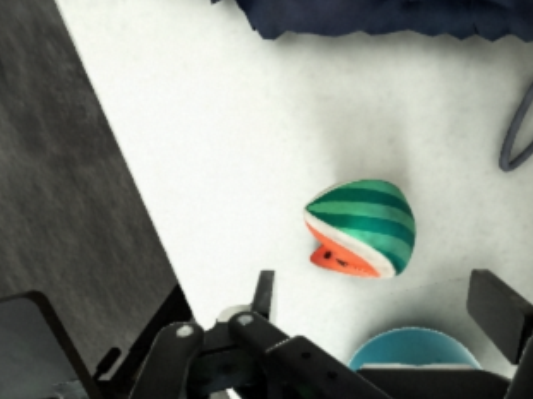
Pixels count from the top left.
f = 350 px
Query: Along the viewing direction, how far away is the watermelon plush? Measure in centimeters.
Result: Roughly 18.2 cm.
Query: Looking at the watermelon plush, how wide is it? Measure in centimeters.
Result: roughly 6.3 cm
